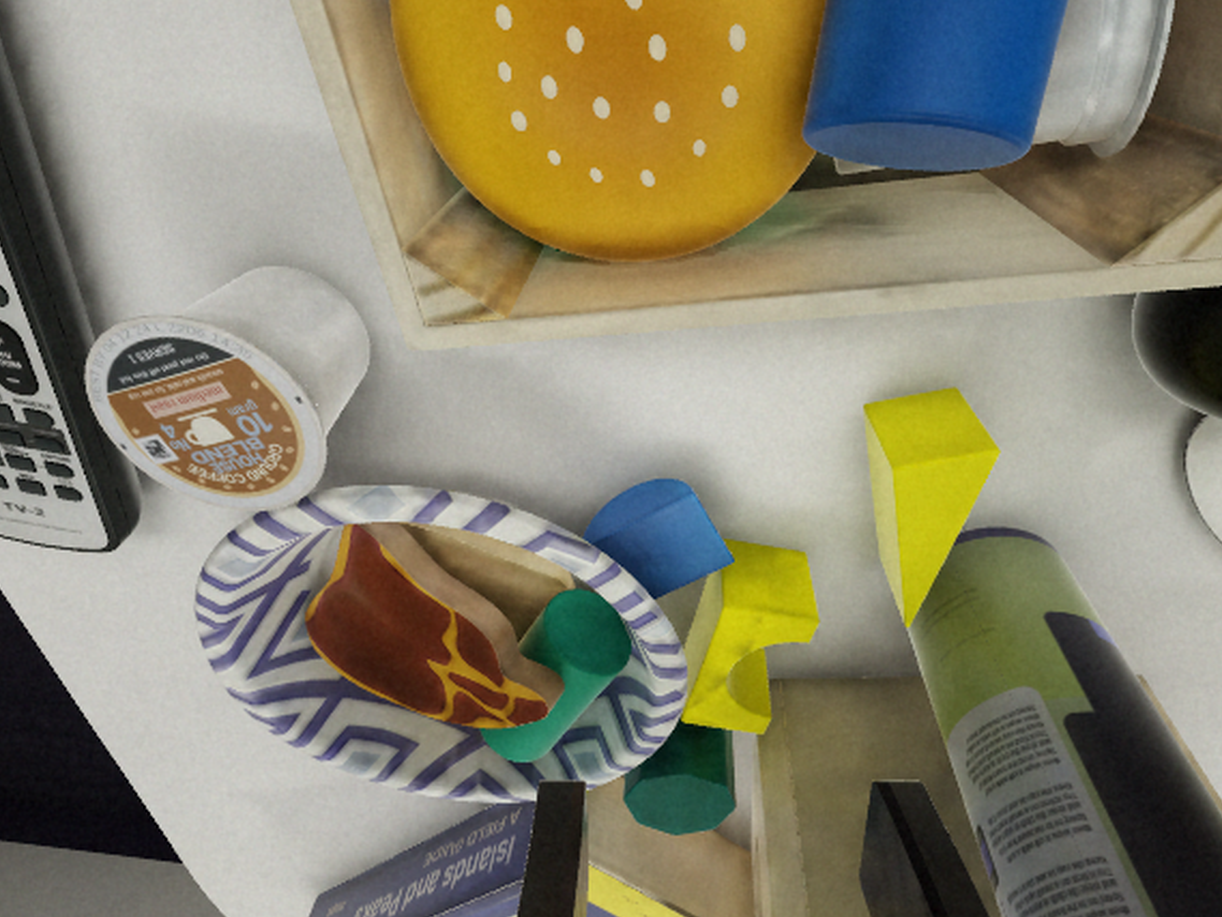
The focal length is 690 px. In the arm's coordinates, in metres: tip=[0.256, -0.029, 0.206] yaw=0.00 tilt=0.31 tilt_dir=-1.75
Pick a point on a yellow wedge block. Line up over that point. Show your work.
Yellow wedge block: pixel (922, 439)
Where the gripper would land: (708, 434)
Offset right in the image ≈ 0.052 m
Offset up in the image ≈ 0.015 m
Image right, in the arm's axes = (cos(yaw), sin(yaw)) = (cos(0.00), sin(0.00)) = (1.000, 0.000)
Image up, in the arm's axes = (-sin(yaw), cos(yaw)) = (0.000, 1.000)
Move = offset right × image right + offset up × image up = 0.052 × (1.000, 0.000) + 0.015 × (0.000, 1.000) = (0.052, 0.015) m
New position = tip + move = (0.256, -0.029) + (0.052, 0.015) = (0.308, -0.014) m
Distance to move = √(0.052² + 0.015²) = 0.054 m
Lined up to begin with (within 0.02 m)? 0.054 ≥ 0.02, so no
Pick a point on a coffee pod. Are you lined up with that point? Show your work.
Coffee pod: pixel (258, 376)
Where the gripper would land: (708, 434)
Offset right in the image ≈ -0.096 m
Offset up in the image ≈ 0.042 m
Image right, in the arm's axes = (cos(yaw), sin(yaw)) = (cos(0.00), sin(0.00)) = (1.000, 0.000)
Image up, in the arm's axes = (-sin(yaw), cos(yaw)) = (0.000, 1.000)
Move = offset right × image right + offset up × image up = -0.096 × (1.000, 0.000) + 0.042 × (0.000, 1.000) = (-0.096, 0.042) m
New position = tip + move = (0.256, -0.029) + (-0.096, 0.042) = (0.160, 0.013) m
Distance to move = √((-0.096)² + 0.042²) = 0.105 m
Lined up (within 0.02 m)? 0.105 ≥ 0.02, so no
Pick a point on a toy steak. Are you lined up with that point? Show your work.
Toy steak: pixel (381, 600)
Where the gripper would land: (708, 434)
Offset right in the image ≈ -0.097 m
Offset up in the image ≈ -0.047 m
Image right, in the arm's axes = (cos(yaw), sin(yaw)) = (cos(0.00), sin(0.00)) = (1.000, 0.000)
Image up, in the arm's axes = (-sin(yaw), cos(yaw)) = (0.000, 1.000)
Move = offset right × image right + offset up × image up = -0.097 × (1.000, 0.000) + (-0.047) × (0.000, 1.000) = (-0.097, -0.047) m
New position = tip + move = (0.256, -0.029) + (-0.097, -0.047) = (0.159, -0.076) m
Distance to move = √((-0.097)² + (-0.047)²) = 0.108 m
Lined up (within 0.02 m)? 0.108 ≥ 0.02, so no
